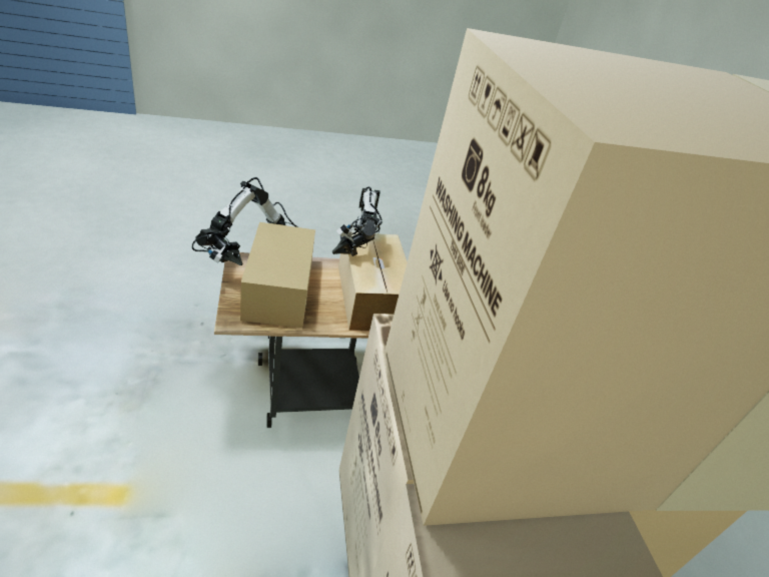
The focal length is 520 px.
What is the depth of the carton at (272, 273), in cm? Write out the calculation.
Physical size ≈ 27.9 cm
Opposite edges: (244, 270), (309, 279)
Apparent size = sqrt((309 - 244)^2 + (279 - 270)^2) = 66 px
Depth = focal length * physical size / apparent size = 520 * 27.9 / 66 = 219.8 cm
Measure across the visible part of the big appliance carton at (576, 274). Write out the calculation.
Physical size ≈ 110.9 cm
Opposite edges: (576, 47), (576, 514)
Apparent size = 514 - 47 = 467 px
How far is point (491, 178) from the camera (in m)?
0.982
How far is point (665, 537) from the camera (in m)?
1.801
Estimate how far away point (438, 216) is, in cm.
126.9
